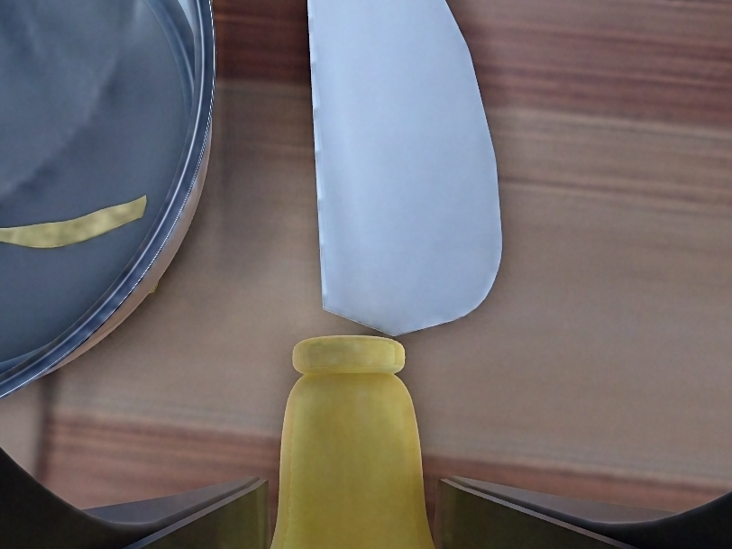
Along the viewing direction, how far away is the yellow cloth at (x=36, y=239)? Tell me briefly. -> Close to 14.0 centimeters.
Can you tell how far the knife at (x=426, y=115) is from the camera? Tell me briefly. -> Somewhere near 12.6 centimeters.
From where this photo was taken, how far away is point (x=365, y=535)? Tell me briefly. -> 10.7 centimeters, roughly.
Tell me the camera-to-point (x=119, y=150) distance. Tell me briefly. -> Approximately 14.2 centimeters.
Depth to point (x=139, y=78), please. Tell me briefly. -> Roughly 14.4 centimeters.
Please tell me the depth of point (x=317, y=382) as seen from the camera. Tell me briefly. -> 11.3 centimeters.
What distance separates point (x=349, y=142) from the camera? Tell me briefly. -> 12.4 centimeters, roughly.
